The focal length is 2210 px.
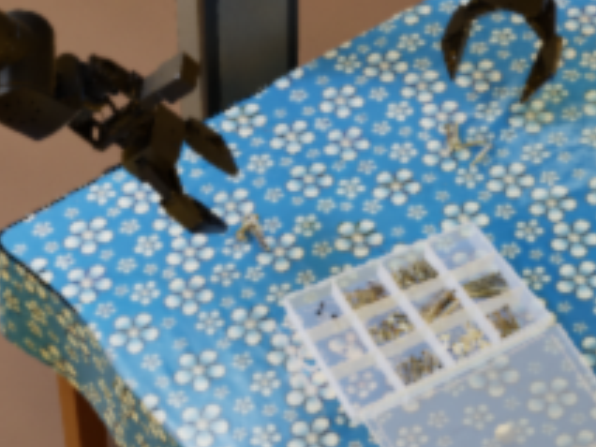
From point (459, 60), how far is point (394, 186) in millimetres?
193

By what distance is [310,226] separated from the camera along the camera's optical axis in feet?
9.172

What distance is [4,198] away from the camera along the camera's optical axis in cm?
381.7

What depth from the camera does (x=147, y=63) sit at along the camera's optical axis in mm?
4049

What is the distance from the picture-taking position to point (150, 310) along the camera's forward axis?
8.859 feet

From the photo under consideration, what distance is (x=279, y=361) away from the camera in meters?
2.647

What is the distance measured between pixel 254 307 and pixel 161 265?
5.31 inches

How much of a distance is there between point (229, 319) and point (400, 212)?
0.912ft

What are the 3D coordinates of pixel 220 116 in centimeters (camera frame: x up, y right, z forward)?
(14.2, -10.2, 292.9)

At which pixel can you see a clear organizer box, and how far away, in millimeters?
(518, 389), 2599 millimeters

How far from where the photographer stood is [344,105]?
115.90 inches

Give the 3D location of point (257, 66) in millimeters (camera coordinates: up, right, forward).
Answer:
(217, -56, 3044)

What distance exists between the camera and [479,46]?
302.2 centimetres

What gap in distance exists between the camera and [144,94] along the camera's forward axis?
2590mm
